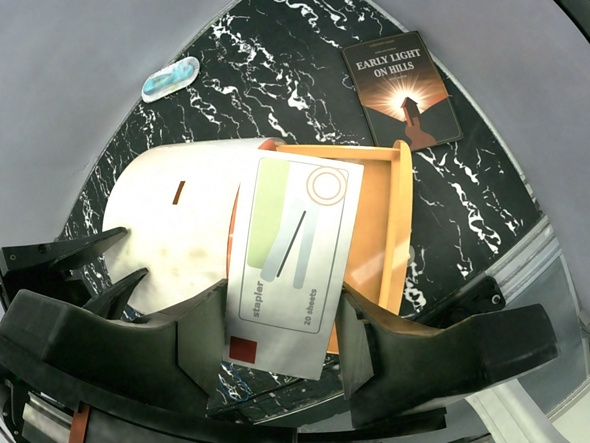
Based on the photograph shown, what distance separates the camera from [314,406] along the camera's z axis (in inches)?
18.27

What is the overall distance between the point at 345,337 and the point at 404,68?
0.413 metres

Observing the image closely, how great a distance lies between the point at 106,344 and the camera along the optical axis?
42mm

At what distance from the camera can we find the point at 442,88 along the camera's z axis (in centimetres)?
34.0

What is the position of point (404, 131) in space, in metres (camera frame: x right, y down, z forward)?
(0.166, -0.137, 0.365)

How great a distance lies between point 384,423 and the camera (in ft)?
0.208

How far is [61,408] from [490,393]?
0.328 meters

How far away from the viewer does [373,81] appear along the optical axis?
36.8 cm

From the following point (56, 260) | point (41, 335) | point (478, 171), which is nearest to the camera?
point (41, 335)

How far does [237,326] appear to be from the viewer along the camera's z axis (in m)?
0.124

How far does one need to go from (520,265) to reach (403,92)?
0.360 meters

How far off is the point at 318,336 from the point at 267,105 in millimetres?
409

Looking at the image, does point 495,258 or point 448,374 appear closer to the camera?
point 448,374

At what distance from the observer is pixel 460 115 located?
0.351m

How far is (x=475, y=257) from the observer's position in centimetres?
36.5

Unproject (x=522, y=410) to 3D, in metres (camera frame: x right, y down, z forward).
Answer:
(0.214, 0.178, 0.137)

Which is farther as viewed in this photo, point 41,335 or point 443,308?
point 443,308

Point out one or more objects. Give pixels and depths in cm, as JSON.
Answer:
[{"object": "small white box", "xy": [286, 255], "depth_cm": 11.8}, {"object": "paperback book", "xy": [398, 66], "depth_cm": 35.4}]
